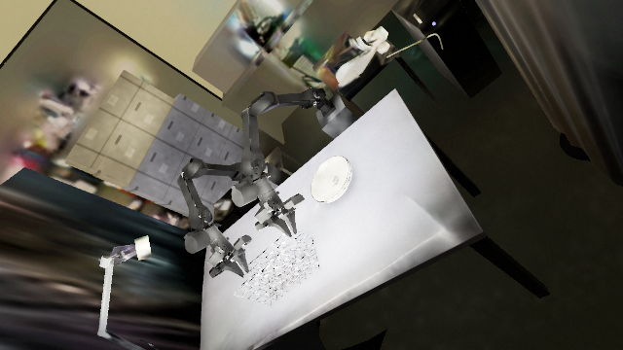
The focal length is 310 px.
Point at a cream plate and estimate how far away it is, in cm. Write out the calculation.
Position in the image: (321, 187)
Edges: (312, 197), (348, 161)
Size in pixels = sqrt((348 - 312)^2 + (197 - 161)^2) = 51 px
True size ≈ 17.9 cm
Distance = focal length * true size / size in pixels = 310 * 17.9 / 51 = 108.8 cm
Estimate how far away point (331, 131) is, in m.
1.356
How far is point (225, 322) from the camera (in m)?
1.200
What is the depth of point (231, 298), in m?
1.244
